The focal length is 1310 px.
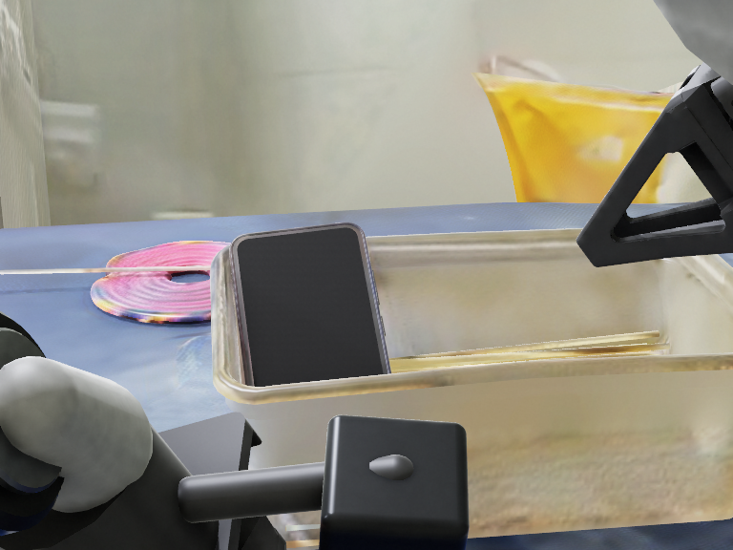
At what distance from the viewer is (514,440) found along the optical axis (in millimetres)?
633

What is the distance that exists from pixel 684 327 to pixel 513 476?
0.18 metres

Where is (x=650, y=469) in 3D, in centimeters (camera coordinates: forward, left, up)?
(65.2, -14.1, -9.7)

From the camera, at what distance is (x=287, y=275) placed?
2.407 ft

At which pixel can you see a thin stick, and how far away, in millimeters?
[616,338], 778 millimeters

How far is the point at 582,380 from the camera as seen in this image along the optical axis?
24.27 inches

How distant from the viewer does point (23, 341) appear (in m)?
0.33

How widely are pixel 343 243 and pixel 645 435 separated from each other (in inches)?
8.14

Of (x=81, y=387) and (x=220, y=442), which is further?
(x=220, y=442)

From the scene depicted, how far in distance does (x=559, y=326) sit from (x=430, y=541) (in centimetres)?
43.6

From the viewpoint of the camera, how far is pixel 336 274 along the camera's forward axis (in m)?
0.73

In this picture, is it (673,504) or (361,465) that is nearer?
(361,465)

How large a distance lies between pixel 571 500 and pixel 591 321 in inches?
6.52

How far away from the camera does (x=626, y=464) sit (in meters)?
0.65

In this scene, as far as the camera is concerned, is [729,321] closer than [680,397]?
No

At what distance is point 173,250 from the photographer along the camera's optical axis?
1.02 metres

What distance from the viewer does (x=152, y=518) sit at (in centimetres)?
37.6

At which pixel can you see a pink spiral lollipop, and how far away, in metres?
(136, 275), 0.967 metres

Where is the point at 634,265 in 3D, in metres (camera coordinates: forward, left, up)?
(0.785, -0.160, 0.005)
